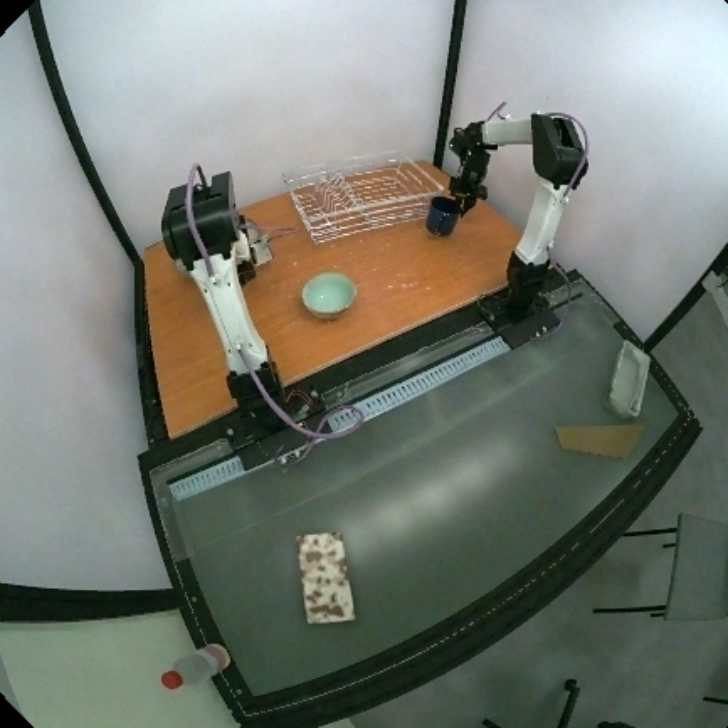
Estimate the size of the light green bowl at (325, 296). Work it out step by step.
Actual size ≈ 12.0 cm
Edge pixels: (301, 295), (356, 295)
Apparent size = 356 - 301 = 55 px
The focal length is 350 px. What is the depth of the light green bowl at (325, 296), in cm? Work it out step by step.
Distance = focal length × actual size / apparent size = 350 × 12.0 / 55 = 76.4 cm
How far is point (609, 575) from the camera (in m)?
1.07
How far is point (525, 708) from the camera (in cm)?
78.9
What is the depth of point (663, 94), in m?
0.40
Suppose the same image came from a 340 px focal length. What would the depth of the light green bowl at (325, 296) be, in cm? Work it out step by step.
Distance = focal length × actual size / apparent size = 340 × 12.0 / 55 = 74.2 cm
